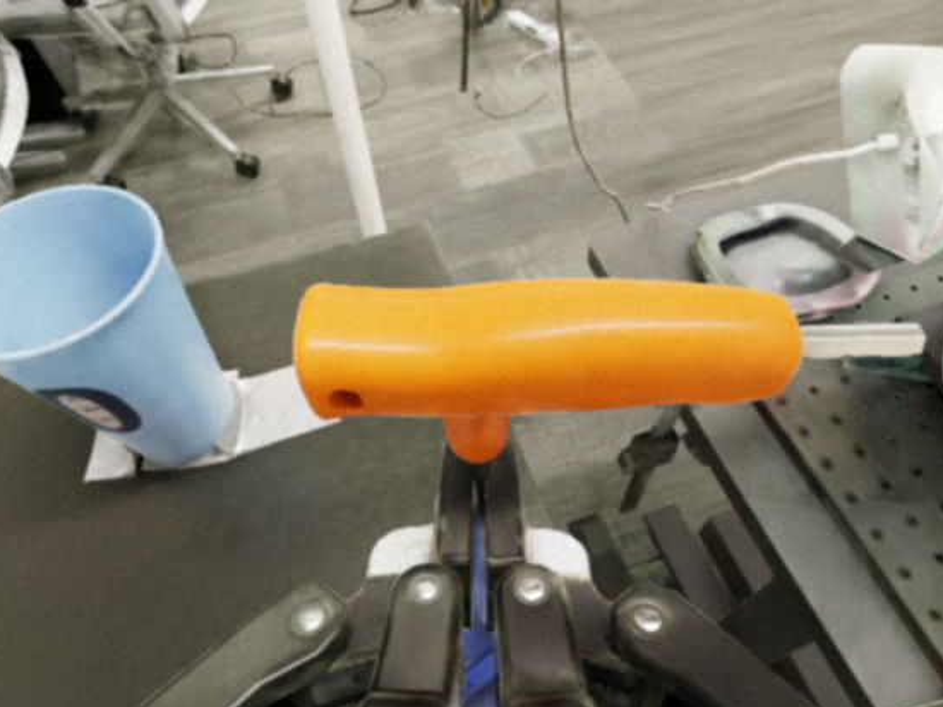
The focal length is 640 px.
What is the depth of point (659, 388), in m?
0.096
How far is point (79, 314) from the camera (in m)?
0.319
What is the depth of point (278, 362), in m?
0.390
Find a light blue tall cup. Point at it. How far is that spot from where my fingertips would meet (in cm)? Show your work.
Where the fingertips would meet: pixel (479, 465), depth ≈ 15.2 cm
Light blue tall cup: pixel (47, 320), depth ≈ 30.5 cm
Forward = object depth − fingertip depth = 30.5 − 15.2 = 15.3 cm
Right of the fingertips ≈ -20.6 cm
Down from the fingertips ≈ -4.6 cm
Total distance = √(forward² + right² + down²) = √(15.3² + (-20.6)² + (-4.6)²) = 26.1 cm
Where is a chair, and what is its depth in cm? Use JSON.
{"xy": [12, 16], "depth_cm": 149.9}
